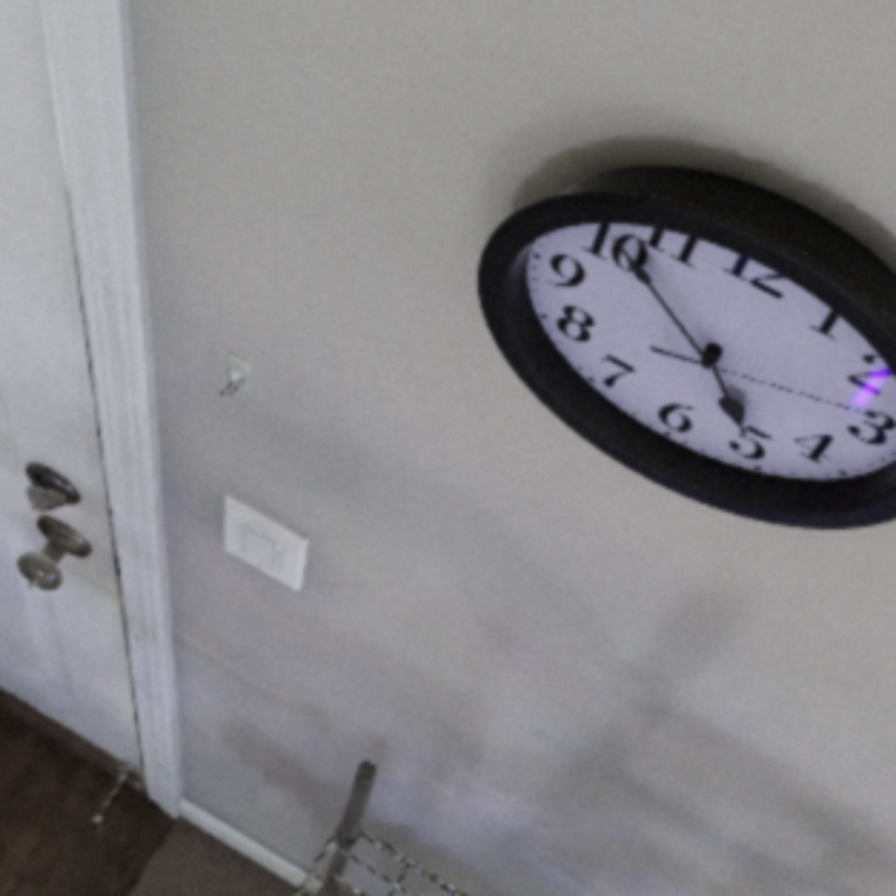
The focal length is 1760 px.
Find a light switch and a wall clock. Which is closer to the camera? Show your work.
Light switch: at (236, 531), depth ≈ 153.5 cm
Wall clock: at (745, 299), depth ≈ 84.4 cm
Depths: 84.4 < 153.5
Closer: wall clock
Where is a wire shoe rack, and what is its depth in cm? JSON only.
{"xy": [356, 805], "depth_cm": 193.6}
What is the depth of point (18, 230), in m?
1.306
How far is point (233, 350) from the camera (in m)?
1.250
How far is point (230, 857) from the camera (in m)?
2.680
